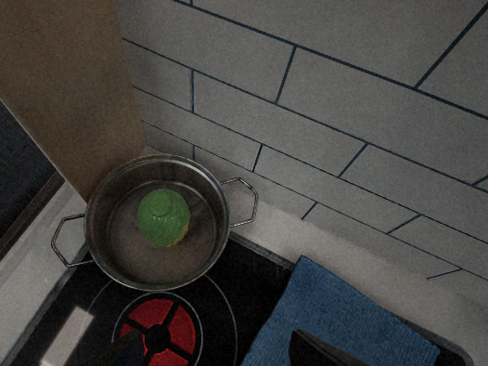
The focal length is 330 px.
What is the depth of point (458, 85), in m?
0.119
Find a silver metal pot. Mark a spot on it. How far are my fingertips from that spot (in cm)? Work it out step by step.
Where the fingertips would meet: at (216, 339), depth ≈ 10.3 cm
Silver metal pot: at (122, 198), depth ≈ 26.1 cm
Forward = object depth − fingertip depth = 26.1 − 10.3 = 15.8 cm
Right of the fingertips ≈ -6.8 cm
Down from the fingertips ≈ -4.1 cm
Straight-line distance = √(forward² + right² + down²) = √(15.8² + (-6.8)² + (-4.1)²) = 17.7 cm
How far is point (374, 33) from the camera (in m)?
0.118
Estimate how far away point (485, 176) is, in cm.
14.5
